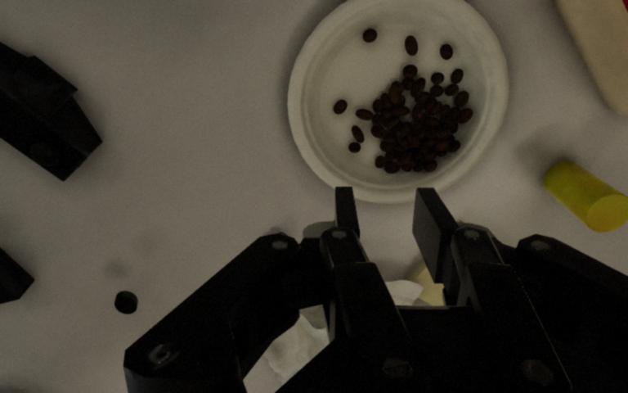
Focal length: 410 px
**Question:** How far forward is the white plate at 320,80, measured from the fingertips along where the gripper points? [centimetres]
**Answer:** 14.1 centimetres

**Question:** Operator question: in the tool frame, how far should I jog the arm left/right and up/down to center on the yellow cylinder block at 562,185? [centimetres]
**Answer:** right by 15.3 centimetres, then down by 4.3 centimetres

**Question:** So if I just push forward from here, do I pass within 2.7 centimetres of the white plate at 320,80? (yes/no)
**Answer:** no

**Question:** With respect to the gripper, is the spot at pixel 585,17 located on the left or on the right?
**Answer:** right

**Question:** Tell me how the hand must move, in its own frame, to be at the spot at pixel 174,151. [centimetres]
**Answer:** left by 13.8 centimetres, then down by 2.6 centimetres, then forward by 14.7 centimetres

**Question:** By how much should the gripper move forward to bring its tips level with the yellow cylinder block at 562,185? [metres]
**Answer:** 0.123 metres

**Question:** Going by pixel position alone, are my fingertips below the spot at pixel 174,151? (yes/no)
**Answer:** yes

